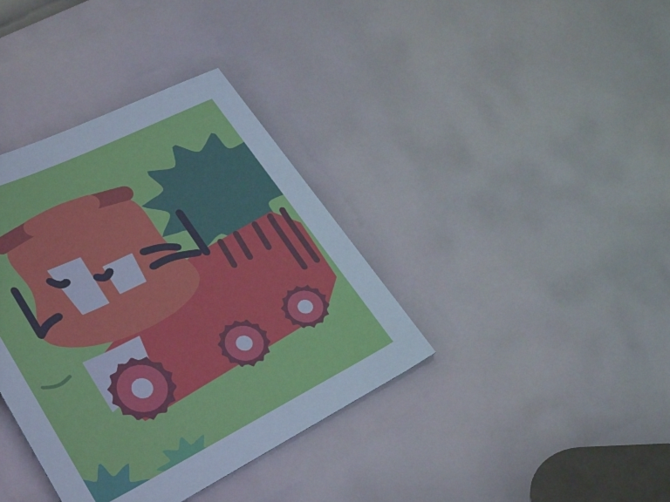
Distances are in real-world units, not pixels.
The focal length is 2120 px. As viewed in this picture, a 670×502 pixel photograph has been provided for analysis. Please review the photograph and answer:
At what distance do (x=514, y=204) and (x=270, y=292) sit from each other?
62 mm

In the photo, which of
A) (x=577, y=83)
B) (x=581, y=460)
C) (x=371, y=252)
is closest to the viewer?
(x=581, y=460)

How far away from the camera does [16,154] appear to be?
476 millimetres

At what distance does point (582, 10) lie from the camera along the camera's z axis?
0.518 m

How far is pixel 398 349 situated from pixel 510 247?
1.56 inches

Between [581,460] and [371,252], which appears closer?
[581,460]

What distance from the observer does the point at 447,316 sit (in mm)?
460

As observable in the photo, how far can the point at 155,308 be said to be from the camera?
0.455m

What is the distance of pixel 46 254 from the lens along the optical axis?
0.461 m

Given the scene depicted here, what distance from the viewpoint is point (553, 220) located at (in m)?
0.478

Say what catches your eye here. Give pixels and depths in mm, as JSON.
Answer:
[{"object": "picture card", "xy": [172, 382], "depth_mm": 444}]

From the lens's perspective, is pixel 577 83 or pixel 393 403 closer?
pixel 393 403

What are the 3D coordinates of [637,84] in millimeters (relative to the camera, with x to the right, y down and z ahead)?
(72, -40, 505)

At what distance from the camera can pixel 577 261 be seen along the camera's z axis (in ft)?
1.548

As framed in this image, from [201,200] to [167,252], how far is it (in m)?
0.016

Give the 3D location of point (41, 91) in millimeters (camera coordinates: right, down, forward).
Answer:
(-68, -37, 491)

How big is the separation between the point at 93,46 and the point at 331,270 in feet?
0.282

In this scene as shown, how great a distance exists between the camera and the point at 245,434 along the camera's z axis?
437 mm
